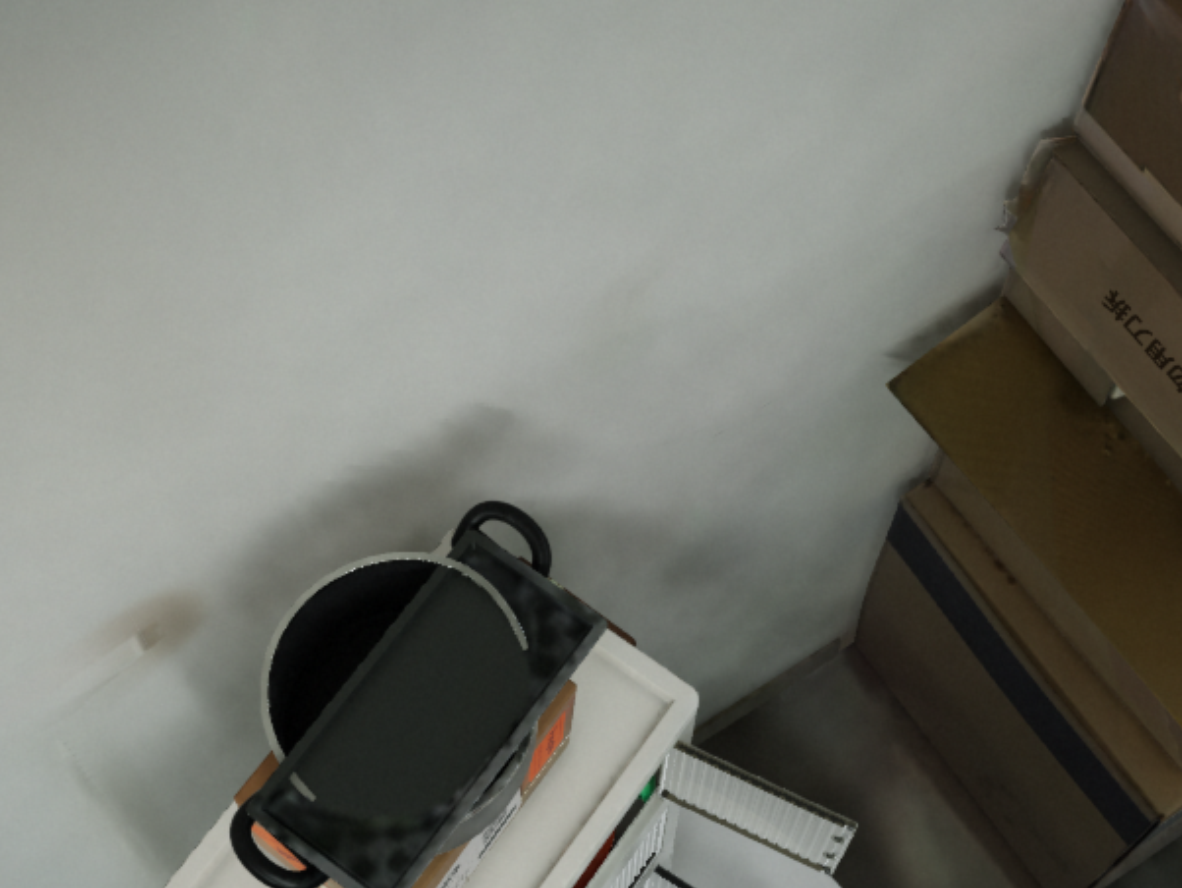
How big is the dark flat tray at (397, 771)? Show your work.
Physical size: about 30.1 cm
Opposite edges: (314, 866), (537, 571)
Size in the image = sqrt((537 - 314)^2 + (866 - 571)^2) = 370 px
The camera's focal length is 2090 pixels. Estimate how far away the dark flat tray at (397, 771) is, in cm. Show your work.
Distance = focal length * physical size / size in the image = 2090 * 30.1 / 370 = 170.0 cm
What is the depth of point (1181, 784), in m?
2.75
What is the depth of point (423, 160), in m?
1.55
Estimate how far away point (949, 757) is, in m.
3.49
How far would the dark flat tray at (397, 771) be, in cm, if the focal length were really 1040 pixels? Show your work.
Distance = focal length * physical size / size in the image = 1040 * 30.1 / 370 = 84.6 cm
